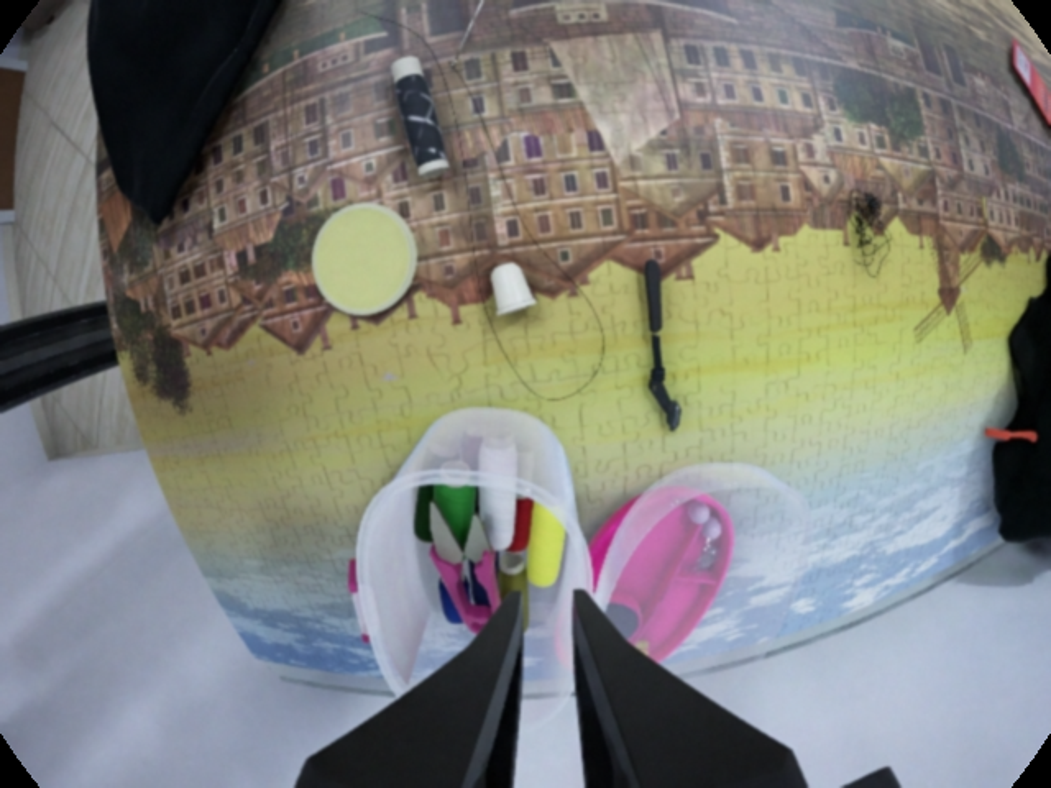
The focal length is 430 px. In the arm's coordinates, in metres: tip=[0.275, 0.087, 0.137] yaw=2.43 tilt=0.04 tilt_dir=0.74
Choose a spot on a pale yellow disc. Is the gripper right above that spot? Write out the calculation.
Pale yellow disc: pixel (371, 242)
Where the gripper would land: (545, 463)
Offset right in the image: about -0.067 m
Offset up in the image: about 0.099 m
Image right, in the arm's axes = (cos(yaw), sin(yaw)) = (cos(2.43), sin(2.43)) = (-0.757, 0.653)
Image up, in the arm's axes = (-sin(yaw), cos(yaw)) = (-0.653, -0.757)
Move = offset right * image right + offset up * image up = -0.067 * (-0.757, 0.653) + 0.099 * (-0.653, -0.757) = (-0.014, -0.119) m
New position = tip + move = (0.275, 0.087) + (-0.014, -0.119) = (0.261, -0.032) m
Distance to move = sqrt((-0.014)^2 + (-0.119)^2) = 0.120 m
Lined up (within 0.02 m)? 0.120 >= 0.02, so no
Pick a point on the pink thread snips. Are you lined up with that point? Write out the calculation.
Pink thread snips: pixel (450, 575)
Where the gripper would land: (545, 463)
Offset right in the image: about -0.042 m
Offset up in the image: about -0.039 m
Image right, in the arm's axes = (cos(yaw), sin(yaw)) = (cos(2.43), sin(2.43)) = (-0.757, 0.653)
Image up, in the arm's axes = (-sin(yaw), cos(yaw)) = (-0.653, -0.757)
Move = offset right * image right + offset up * image up = -0.042 * (-0.757, 0.653) + (-0.039) * (-0.653, -0.757) = (0.057, 0.002) m
New position = tip + move = (0.275, 0.087) + (0.057, 0.002) = (0.332, 0.089) m
Distance to move = sqrt(0.057^2 + 0.002^2) = 0.057 m
Lined up (within 0.02 m)? 0.057 >= 0.02, so no
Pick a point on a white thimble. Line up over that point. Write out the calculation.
White thimble: pixel (518, 289)
Where the gripper would land: (545, 463)
Offset right in the image: about -0.009 m
Offset up in the image: about 0.076 m
Image right, in the arm's axes = (cos(yaw), sin(yaw)) = (cos(2.43), sin(2.43)) = (-0.757, 0.653)
Image up, in the arm's axes = (-sin(yaw), cos(yaw)) = (-0.653, -0.757)
Move = offset right * image right + offset up * image up = -0.009 * (-0.757, 0.653) + 0.076 * (-0.653, -0.757) = (-0.043, -0.063) m
New position = tip + move = (0.275, 0.087) + (-0.043, -0.063) = (0.232, 0.024) m
Distance to move = sqrt((-0.043)^2 + (-0.063)^2) = 0.076 m
Already lined up (within 0.02 m)? 0.076 >= 0.02, so no
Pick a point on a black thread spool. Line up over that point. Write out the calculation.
Black thread spool: pixel (431, 145)
Where the gripper would land: (545, 463)
Offset right in the image: about -0.039 m
Offset up in the image: about 0.134 m
Image right, in the arm's axes = (cos(yaw), sin(yaw)) = (cos(2.43), sin(2.43)) = (-0.757, 0.653)
Image up, in the arm's axes = (-sin(yaw), cos(yaw)) = (-0.653, -0.757)
Move = offset right * image right + offset up * image up = -0.039 * (-0.757, 0.653) + 0.134 * (-0.653, -0.757) = (-0.058, -0.127) m
New position = tip + move = (0.275, 0.087) + (-0.058, -0.127) = (0.217, -0.040) m
Distance to move = sqrt((-0.058)^2 + (-0.127)^2) = 0.140 m
Already lined up (within 0.02 m)? 0.140 >= 0.02, so no
